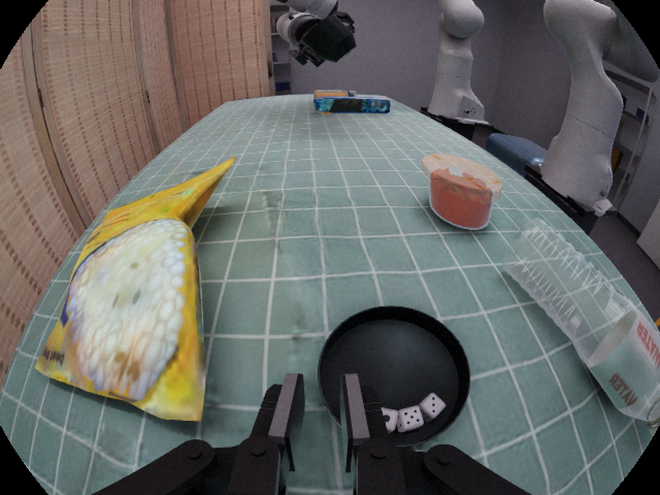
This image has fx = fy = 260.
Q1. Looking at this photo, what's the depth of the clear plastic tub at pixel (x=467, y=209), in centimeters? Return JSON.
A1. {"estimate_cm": 21.8}

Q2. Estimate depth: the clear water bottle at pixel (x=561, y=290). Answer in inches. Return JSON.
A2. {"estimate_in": 5.0}

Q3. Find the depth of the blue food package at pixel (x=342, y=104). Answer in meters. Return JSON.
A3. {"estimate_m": 0.615}

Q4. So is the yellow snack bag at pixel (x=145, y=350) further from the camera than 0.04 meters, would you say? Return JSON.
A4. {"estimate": true}

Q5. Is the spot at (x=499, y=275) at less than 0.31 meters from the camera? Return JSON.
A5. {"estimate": true}

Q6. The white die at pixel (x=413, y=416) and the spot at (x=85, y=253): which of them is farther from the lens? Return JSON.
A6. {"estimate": "spot at (x=85, y=253)"}

